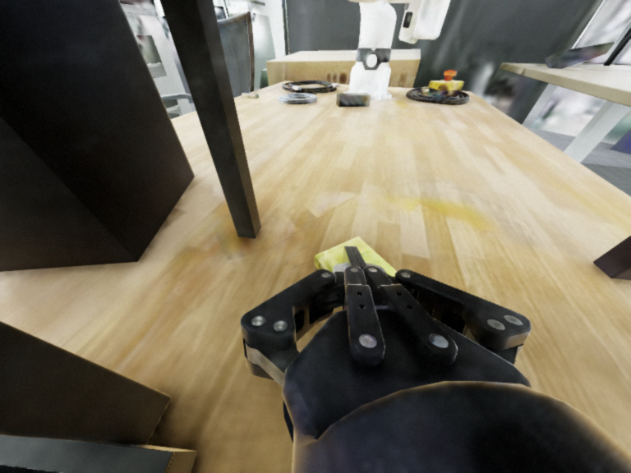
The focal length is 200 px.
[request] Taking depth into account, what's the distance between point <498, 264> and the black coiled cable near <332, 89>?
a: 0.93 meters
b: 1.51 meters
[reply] a
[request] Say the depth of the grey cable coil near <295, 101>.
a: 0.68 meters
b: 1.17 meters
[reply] a
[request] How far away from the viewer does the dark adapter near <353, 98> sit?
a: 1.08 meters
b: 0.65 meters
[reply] b
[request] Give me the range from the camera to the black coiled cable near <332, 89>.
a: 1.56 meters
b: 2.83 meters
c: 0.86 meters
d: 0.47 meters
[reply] c
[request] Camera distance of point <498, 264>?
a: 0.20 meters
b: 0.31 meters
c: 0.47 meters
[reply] a
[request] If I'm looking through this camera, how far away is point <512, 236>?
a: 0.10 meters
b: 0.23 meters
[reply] b
